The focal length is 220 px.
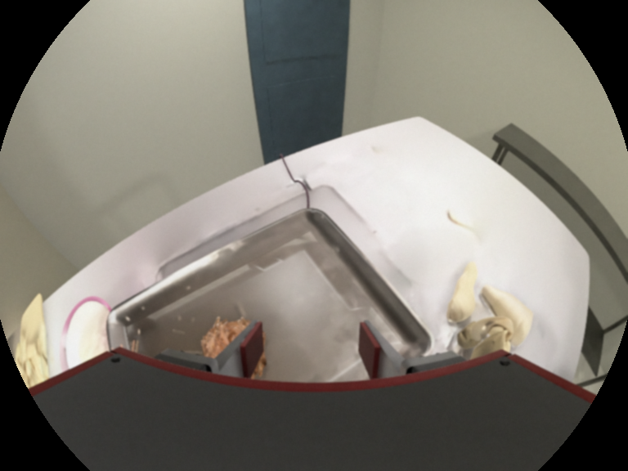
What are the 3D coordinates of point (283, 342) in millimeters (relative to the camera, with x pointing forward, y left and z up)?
(206, 31, -107)

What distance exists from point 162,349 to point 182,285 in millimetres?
82

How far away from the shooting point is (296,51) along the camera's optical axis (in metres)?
1.27

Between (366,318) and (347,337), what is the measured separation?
29 mm

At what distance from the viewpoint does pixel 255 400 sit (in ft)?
0.16

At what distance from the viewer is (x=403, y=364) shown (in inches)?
2.83

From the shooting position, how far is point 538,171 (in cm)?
70.7

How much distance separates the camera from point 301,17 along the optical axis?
1062mm

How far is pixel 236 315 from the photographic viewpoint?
0.727 feet

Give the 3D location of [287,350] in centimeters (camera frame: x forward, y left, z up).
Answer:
(20.0, 2.6, -11.4)

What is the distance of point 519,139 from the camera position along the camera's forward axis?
0.88 meters

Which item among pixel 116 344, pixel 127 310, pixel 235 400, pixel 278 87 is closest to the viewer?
pixel 235 400

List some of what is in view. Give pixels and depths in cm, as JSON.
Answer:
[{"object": "pale dough roll", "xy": [459, 303], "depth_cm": 29.9}]

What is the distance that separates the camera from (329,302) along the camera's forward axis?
232mm

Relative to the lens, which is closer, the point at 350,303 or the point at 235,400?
the point at 235,400

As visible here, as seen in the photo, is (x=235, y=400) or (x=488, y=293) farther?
(x=488, y=293)

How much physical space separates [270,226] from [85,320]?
37.0 cm

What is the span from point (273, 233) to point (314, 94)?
1823 mm
